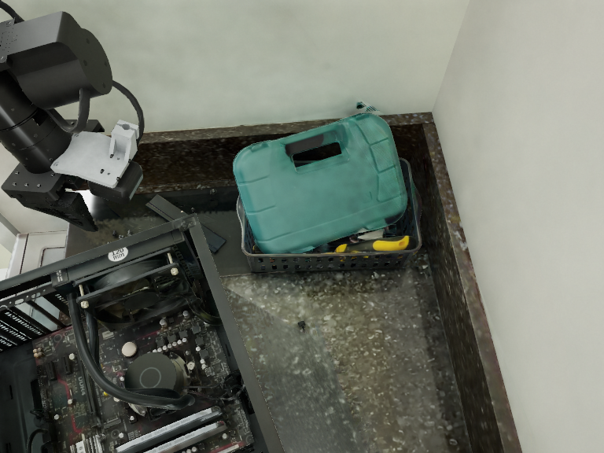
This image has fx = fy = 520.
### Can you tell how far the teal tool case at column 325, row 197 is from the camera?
745 mm from the camera.

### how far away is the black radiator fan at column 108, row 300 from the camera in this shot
It's 623 mm away.

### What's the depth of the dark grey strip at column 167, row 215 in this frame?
That's 846 mm.

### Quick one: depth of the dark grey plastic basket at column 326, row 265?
About 779 mm.

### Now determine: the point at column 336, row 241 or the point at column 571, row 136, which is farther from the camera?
Looks like the point at column 336, row 241.

